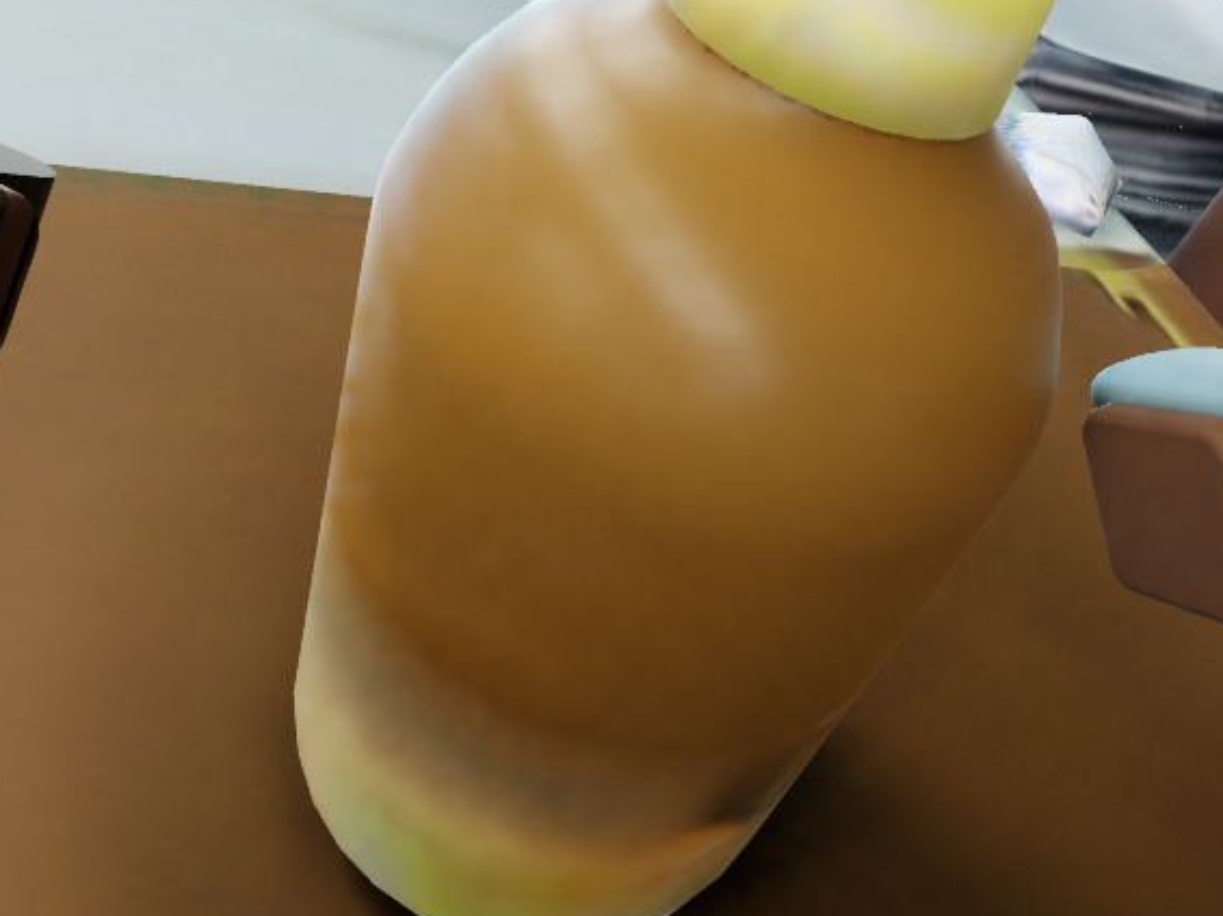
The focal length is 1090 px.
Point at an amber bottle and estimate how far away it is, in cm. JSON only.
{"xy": [524, 629], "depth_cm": 9.3}
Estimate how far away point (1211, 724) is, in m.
0.214
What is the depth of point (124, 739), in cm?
14.0
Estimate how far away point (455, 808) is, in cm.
11.3
